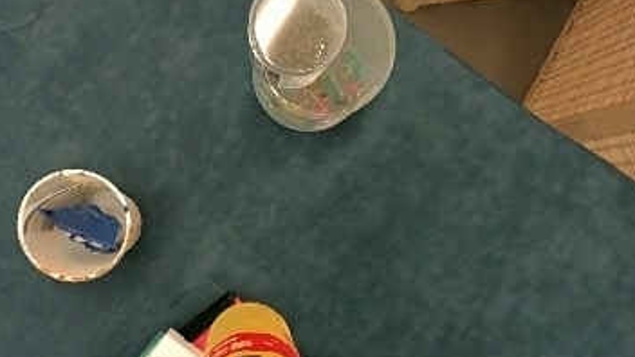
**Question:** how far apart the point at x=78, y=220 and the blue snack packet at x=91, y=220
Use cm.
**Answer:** 1.0

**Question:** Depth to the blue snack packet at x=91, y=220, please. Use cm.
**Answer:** 26.0

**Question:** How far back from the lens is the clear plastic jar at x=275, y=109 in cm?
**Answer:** 34.1

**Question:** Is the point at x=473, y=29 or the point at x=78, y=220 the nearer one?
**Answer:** point at x=78, y=220

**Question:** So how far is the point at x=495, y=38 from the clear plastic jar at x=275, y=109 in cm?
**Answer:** 111.3

